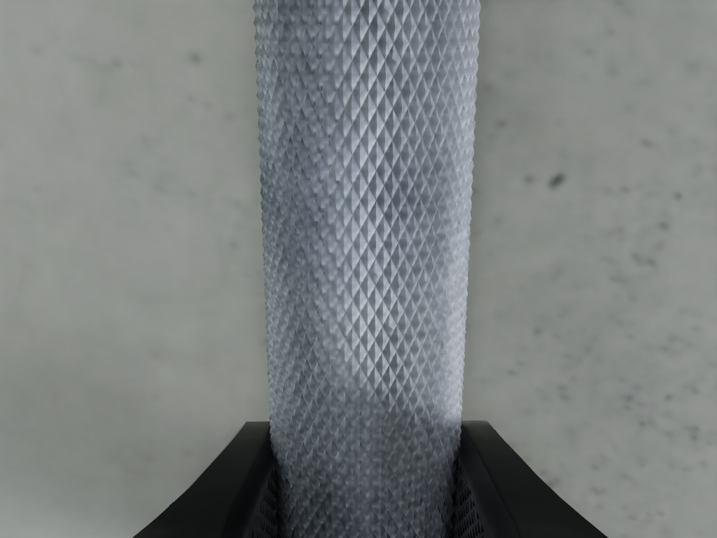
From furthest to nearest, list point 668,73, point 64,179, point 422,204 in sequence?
1. point 64,179
2. point 668,73
3. point 422,204

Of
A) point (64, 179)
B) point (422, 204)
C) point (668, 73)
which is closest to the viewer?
point (422, 204)

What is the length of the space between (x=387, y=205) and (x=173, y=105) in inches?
3.22

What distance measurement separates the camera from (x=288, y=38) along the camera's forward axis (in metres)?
0.08

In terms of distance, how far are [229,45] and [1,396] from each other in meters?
0.09

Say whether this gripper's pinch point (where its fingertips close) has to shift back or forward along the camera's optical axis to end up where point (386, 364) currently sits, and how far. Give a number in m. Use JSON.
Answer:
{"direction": "back", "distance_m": 0.029}

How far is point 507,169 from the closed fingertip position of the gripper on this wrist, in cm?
6.4

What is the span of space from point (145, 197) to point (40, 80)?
2.9cm

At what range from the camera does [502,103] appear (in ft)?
0.48

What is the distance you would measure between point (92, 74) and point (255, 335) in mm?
60

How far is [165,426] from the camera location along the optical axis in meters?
0.18

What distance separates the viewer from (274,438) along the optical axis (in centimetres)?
10.5

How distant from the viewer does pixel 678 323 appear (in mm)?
157

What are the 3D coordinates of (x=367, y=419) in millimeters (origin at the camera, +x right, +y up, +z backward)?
(1, -17, -95)

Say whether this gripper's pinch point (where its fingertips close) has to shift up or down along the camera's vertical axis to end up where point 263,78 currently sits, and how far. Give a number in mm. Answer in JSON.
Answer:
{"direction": "up", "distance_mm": 52}

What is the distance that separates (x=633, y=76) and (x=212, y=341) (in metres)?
0.10

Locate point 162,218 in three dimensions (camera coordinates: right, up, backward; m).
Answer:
(-0.039, 0.010, -0.163)

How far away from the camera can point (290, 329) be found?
0.312 ft

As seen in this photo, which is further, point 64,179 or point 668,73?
point 64,179

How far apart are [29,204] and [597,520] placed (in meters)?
0.13

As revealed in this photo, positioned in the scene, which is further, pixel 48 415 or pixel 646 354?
pixel 48 415

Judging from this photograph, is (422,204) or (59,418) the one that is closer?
(422,204)

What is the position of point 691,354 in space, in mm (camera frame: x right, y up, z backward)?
(64, -17, -159)

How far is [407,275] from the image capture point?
0.09 meters

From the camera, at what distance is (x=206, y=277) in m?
0.17

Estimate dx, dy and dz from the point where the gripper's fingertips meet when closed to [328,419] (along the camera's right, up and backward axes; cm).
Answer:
(-0.5, 1.3, 2.5)

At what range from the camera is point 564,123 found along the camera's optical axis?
148mm
